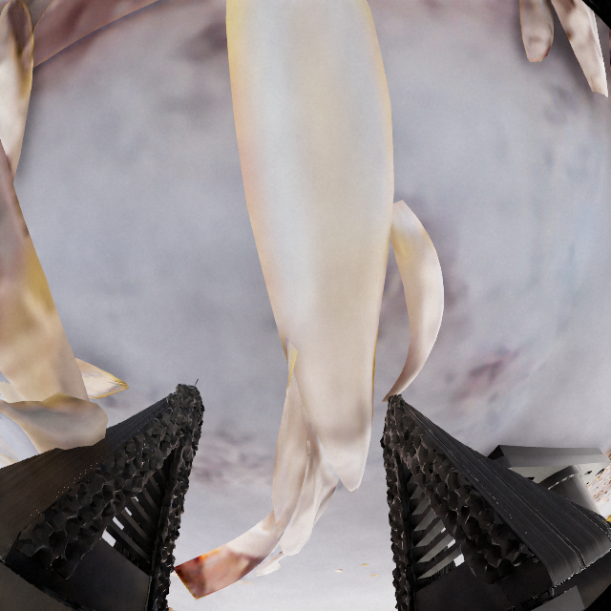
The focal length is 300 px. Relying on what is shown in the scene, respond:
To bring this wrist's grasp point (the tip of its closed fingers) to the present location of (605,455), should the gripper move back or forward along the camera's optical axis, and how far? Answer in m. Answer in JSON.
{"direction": "forward", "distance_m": 0.066}

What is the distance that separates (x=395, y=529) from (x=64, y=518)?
0.084m

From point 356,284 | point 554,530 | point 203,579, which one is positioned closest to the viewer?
point 554,530

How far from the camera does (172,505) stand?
0.224ft

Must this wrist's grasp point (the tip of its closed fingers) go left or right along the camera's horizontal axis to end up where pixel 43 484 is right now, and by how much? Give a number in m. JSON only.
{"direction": "left", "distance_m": 0.039}

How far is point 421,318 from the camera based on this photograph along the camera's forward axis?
6.8 cm

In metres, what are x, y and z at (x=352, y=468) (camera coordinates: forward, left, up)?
(0.115, -0.020, -0.070)

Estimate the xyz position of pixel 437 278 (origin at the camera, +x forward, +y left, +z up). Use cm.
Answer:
(6.8, -3.2, 0.7)

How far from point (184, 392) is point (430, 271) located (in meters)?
0.075

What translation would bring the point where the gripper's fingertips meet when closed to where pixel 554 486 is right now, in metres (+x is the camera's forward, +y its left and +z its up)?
(0.045, -0.191, -0.102)

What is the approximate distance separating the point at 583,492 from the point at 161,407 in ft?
0.908

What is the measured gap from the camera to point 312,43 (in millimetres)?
31

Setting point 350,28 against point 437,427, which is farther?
point 437,427

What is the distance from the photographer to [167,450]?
67mm

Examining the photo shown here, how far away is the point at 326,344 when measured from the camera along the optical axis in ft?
0.233

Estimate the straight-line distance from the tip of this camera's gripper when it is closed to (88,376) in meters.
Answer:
0.108

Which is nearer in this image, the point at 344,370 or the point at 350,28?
the point at 350,28

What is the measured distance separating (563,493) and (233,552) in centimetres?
22.7

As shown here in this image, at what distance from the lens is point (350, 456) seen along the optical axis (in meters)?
0.108

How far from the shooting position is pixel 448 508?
0.048 m

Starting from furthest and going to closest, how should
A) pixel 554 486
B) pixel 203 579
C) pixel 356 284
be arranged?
pixel 554 486, pixel 203 579, pixel 356 284

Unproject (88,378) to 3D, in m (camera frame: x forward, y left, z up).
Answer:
(0.121, 0.110, -0.037)

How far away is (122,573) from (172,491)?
0.030m

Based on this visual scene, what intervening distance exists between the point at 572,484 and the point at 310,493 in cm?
21.2

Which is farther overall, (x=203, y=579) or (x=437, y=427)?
(x=203, y=579)

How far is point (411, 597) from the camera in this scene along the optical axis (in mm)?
49

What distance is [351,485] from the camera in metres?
0.127
